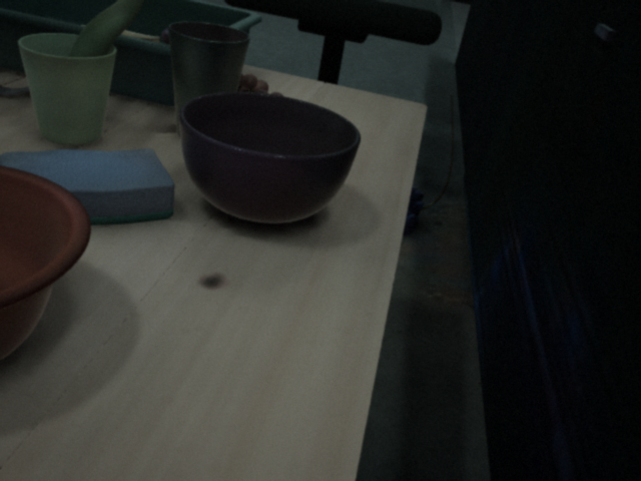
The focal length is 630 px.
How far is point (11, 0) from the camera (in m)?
0.844
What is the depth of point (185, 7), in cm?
88.2
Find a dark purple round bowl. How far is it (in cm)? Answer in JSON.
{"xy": [271, 160], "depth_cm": 42.6}
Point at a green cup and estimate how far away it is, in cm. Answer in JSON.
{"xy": [59, 115], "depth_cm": 54.3}
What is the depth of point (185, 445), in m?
0.295
